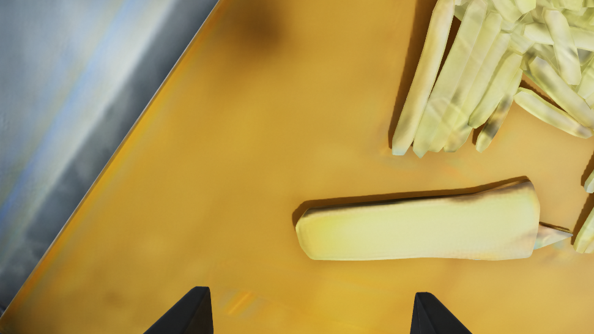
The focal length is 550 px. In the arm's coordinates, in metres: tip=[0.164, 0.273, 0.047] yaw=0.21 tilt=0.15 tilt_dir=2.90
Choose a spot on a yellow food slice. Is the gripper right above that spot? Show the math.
Yellow food slice: pixel (503, 221)
Going straight down, the gripper lands at: (347, 152)
Gap right in the picture: about 0.050 m
Gap up in the picture: about -0.018 m
Picture right, in the arm's axes = (cos(yaw), sin(yaw)) = (cos(0.21), sin(0.21)) = (0.978, 0.208)
Picture up, in the arm's axes = (-sin(yaw), cos(yaw)) = (-0.208, 0.978)
Move = gap right * picture right + gap up * picture up = 0.050 * (0.978, 0.208) + (-0.018) * (-0.208, 0.978) = (0.053, -0.007) m
Goal = tip + move = (0.164, 0.273) + (0.053, -0.007) = (0.217, 0.266) m
Length of the move = sqrt(0.053^2 + (-0.007)^2) = 0.053 m
Lined up (within 0.02 m)? 0.053 >= 0.02, so no
